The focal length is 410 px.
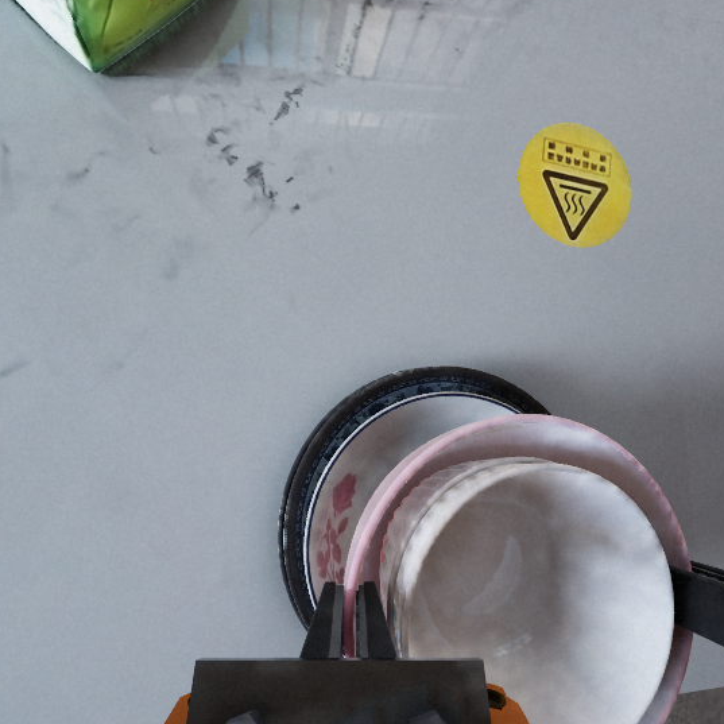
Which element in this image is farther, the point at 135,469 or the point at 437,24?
the point at 437,24

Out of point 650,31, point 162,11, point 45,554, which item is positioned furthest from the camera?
point 650,31

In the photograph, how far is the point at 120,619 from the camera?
230mm

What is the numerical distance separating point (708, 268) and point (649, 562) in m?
0.29

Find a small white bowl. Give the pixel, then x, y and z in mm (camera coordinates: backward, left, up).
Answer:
[397,549], at (-160, -14, -74)

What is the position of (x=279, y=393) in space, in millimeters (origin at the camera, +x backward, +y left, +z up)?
(-263, 53, -20)

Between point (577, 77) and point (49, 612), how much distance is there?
1.688 feet

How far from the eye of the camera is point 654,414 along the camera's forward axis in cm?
32.0

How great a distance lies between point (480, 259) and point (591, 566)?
0.669ft

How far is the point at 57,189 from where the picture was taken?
25.0 cm

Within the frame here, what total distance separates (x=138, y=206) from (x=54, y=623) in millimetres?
249

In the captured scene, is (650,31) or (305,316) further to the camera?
(650,31)

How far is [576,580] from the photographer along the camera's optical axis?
0.655 ft

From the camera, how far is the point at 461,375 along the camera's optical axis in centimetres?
25.9

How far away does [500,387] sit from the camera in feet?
0.87

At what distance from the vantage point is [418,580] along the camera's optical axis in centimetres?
19.6

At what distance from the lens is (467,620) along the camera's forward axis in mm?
201

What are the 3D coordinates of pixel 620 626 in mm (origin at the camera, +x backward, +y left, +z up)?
(-177, -112, -115)
